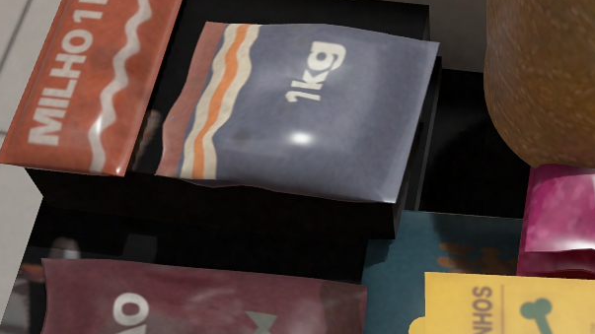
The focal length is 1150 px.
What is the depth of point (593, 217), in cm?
89.8
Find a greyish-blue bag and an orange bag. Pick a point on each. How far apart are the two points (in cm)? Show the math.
Greyish-blue bag: at (240, 87), depth ≈ 98.7 cm
Orange bag: at (70, 103), depth ≈ 101.6 cm
Offset in the image plane ≈ 15.5 cm
Depth offset = 101.6 - 98.7 = 2.9 cm
Distance = √(offset in the image plane² + depth offset²) = √(15.5² + 2.9²) = 15.8 cm
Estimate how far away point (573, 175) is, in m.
0.90
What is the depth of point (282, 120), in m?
0.97
